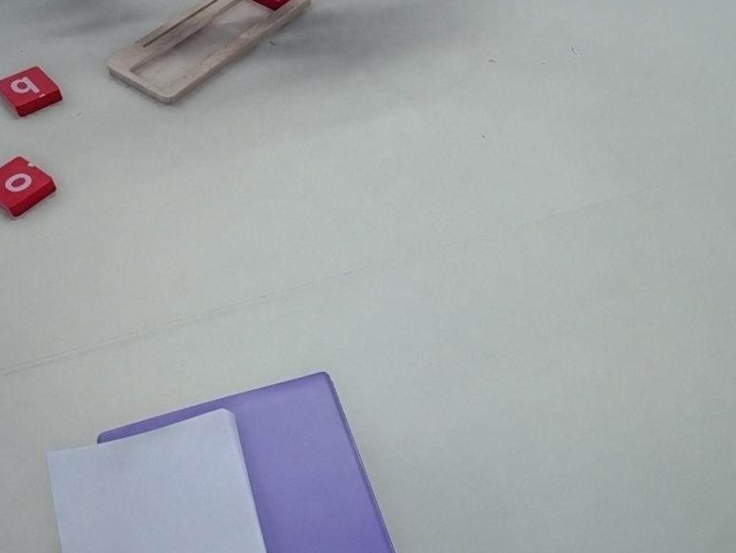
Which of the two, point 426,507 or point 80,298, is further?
point 80,298

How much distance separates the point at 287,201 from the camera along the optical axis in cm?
40.6

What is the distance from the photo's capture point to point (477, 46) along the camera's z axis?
0.522 metres

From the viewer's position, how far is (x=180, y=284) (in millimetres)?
361

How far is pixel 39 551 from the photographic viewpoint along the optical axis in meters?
0.273

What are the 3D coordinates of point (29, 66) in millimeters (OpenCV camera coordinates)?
(-246, -152, 460)

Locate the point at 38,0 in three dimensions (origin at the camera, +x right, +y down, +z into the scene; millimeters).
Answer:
(-263, -219, 506)

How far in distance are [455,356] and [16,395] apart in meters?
0.230

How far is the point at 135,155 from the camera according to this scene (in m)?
0.418

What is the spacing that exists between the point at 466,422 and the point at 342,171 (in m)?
0.190

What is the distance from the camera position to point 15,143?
414 mm

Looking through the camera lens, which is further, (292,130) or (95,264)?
(292,130)

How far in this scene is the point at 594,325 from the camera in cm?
37.0

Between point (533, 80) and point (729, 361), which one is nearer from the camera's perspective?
point (729, 361)

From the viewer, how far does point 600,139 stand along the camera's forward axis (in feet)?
1.535

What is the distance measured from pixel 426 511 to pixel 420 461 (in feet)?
0.081

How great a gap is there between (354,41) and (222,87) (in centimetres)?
11.8

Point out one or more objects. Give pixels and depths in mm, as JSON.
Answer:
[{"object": "wooden tray", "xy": [157, 58], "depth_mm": 473}]
